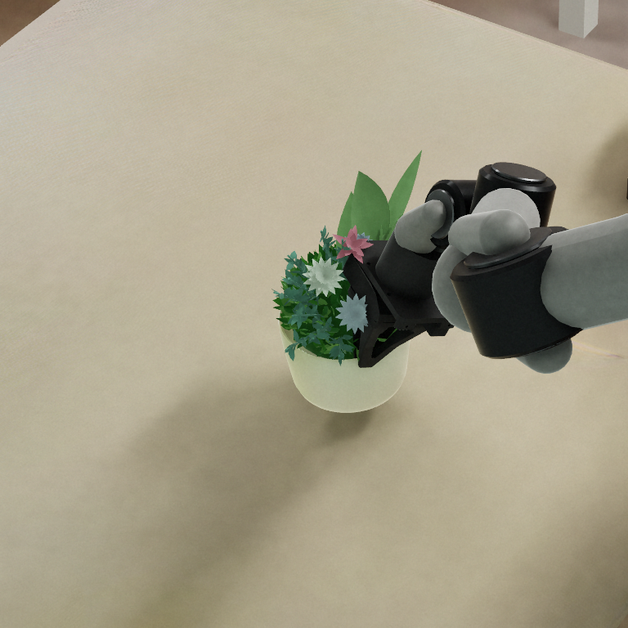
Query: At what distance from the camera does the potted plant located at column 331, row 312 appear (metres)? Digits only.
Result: 1.88
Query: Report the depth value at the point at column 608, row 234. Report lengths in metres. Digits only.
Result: 1.38
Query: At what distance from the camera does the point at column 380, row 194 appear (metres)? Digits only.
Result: 1.87
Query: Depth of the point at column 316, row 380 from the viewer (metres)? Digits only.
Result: 1.92
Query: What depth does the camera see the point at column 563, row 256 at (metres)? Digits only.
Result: 1.39
